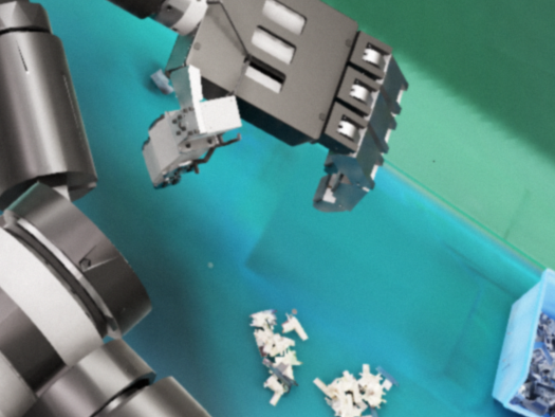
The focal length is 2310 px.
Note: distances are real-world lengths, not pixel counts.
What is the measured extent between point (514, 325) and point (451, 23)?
33.3 cm

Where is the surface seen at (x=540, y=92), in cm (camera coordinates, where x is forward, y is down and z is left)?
(224.4, -11.2, -25.5)

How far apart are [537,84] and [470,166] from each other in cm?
13.6

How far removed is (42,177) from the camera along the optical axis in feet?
5.105

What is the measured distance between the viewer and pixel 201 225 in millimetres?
1988

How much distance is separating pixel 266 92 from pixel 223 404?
0.340 m

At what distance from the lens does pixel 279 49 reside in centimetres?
170.5

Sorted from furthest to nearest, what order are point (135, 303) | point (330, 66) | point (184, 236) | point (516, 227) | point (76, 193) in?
1. point (516, 227)
2. point (184, 236)
3. point (330, 66)
4. point (76, 193)
5. point (135, 303)

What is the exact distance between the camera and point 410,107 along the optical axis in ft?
7.106

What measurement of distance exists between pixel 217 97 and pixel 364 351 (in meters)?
0.392

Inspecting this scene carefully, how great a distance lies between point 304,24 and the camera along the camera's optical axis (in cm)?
171.4

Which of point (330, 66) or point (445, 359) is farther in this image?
point (445, 359)

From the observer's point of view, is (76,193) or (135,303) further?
(76,193)

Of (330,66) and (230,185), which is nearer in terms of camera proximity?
(330,66)

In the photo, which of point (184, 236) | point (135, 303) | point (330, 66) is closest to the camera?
point (135, 303)

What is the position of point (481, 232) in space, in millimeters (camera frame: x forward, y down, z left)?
(2115, 22, -186)

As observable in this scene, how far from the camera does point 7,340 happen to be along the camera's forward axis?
1180 mm

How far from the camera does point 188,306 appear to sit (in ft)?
6.386

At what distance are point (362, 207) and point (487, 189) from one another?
5.96 inches

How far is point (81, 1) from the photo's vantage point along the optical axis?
6.692ft

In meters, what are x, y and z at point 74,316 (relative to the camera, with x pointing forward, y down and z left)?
(1.199, 0.056, 0.105)

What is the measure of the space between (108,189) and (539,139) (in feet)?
1.548

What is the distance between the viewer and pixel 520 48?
2.259 meters
